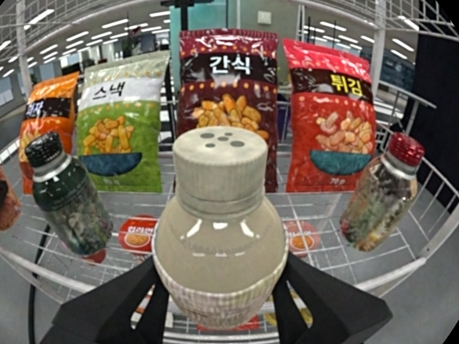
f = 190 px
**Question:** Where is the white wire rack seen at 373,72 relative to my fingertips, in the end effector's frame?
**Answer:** right 10.5in; up 6.4in; forward 7.5in

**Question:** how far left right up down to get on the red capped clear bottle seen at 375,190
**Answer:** right 5.5in; up 0.8in

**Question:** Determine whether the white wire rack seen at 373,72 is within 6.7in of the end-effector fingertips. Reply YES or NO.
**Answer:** NO

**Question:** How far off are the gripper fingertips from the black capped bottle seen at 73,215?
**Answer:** 5.2in

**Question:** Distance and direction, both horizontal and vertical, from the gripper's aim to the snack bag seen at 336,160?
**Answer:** right 6.1in; up 0.6in

